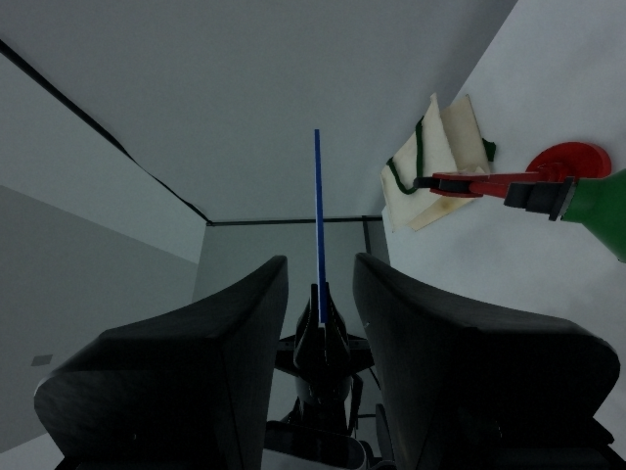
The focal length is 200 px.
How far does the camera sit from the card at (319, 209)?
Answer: Estimated at 4.8 in.
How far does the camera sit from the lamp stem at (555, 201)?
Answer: Estimated at 5.8 in.
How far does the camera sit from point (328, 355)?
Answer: Estimated at 7.3 in.
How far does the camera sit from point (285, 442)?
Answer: Estimated at 6.3 in.
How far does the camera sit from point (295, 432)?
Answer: Estimated at 6.6 in.
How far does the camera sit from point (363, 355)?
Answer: Estimated at 8.3 in.
